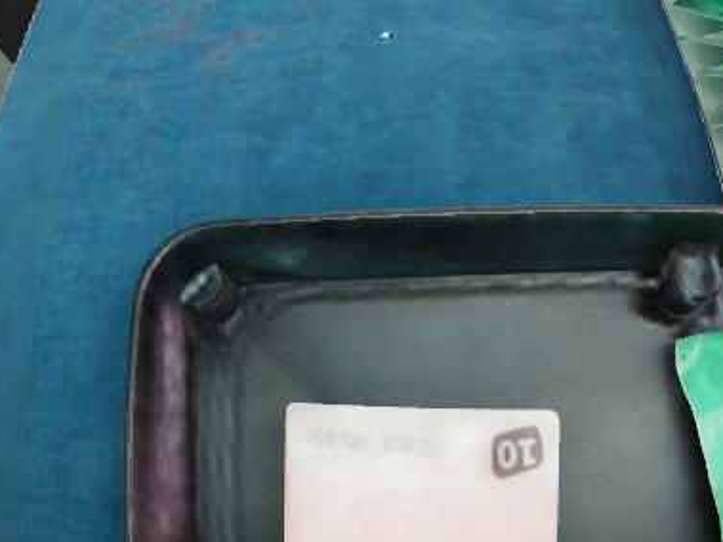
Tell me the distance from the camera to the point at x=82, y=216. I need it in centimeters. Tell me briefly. Around 17.8 centimetres.
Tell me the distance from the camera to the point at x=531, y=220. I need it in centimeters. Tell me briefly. Around 12.6 centimetres.
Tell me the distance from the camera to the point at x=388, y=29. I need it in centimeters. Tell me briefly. Around 19.0 centimetres.
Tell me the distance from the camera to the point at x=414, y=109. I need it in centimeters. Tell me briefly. Around 17.8 centimetres.
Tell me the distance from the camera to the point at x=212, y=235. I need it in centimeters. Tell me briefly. Around 13.2 centimetres.
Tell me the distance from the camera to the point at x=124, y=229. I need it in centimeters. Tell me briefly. Around 17.4 centimetres.
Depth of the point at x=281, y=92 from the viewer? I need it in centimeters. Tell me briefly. About 18.5 centimetres from the camera.
